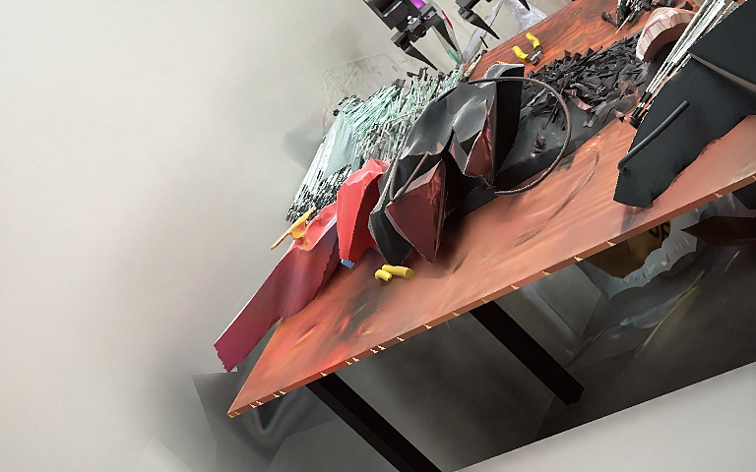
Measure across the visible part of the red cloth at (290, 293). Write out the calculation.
Actual span ≈ 8.8 cm
Edges: (268, 276), (306, 305)
Span in the image = √((306 - 268)² + (305 - 276)²) = 48 px
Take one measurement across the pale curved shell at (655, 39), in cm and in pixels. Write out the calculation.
Actual span ≈ 9.8 cm
Edges: (642, 60), (677, 8)
Span in the image = √((677 - 642)² + (60 - 8)²) = 63 px
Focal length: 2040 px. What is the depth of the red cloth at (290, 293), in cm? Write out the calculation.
Depth = focal length · actual span / span in the image = 2040 · 8.8 / 48 = 374.0 cm
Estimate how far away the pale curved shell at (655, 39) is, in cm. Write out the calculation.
Depth = focal length · actual span / span in the image = 2040 · 9.8 / 63 = 317.3 cm
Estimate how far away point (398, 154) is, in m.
3.547
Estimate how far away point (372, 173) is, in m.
3.553
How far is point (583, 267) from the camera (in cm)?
444.2
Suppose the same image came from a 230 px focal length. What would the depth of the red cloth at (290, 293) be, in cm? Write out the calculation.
Depth = focal length · actual span / span in the image = 230 · 8.8 / 48 = 42.2 cm
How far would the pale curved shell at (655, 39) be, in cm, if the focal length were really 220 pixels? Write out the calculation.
Depth = focal length · actual span / span in the image = 220 · 9.8 / 63 = 34.2 cm
